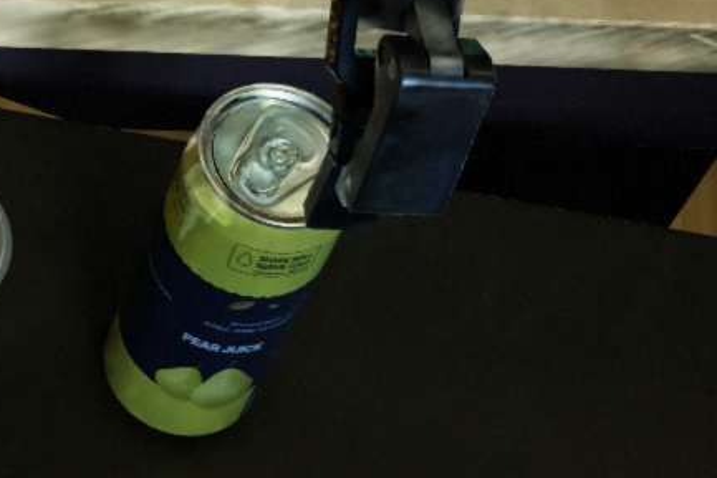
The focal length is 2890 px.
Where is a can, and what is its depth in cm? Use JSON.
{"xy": [189, 318], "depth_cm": 95.6}
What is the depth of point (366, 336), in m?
1.065
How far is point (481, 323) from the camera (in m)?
1.080
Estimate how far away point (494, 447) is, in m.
1.051
